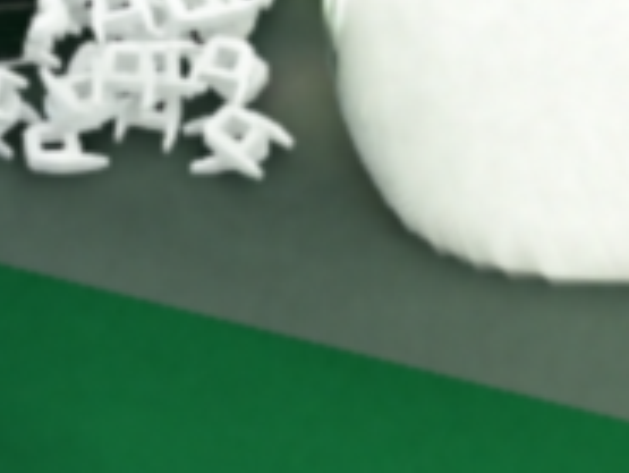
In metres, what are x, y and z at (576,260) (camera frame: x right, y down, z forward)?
(0.096, 0.009, 1.488)

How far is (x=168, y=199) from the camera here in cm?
151.2

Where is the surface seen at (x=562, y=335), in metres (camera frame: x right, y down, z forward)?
(0.090, 0.036, 1.479)

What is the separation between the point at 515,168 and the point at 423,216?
0.127 ft

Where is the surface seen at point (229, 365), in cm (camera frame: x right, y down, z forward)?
(-3.1, 4.7, 146.4)

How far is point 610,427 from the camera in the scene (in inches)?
57.24

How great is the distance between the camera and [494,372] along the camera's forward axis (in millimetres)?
1467

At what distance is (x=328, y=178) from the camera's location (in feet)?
4.990

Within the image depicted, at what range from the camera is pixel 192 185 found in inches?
59.70

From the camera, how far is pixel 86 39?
156.0cm

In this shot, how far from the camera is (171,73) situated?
1.525 m

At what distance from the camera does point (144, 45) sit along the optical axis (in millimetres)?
1522

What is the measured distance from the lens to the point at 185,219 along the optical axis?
1.506 metres

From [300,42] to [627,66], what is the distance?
0.143 m
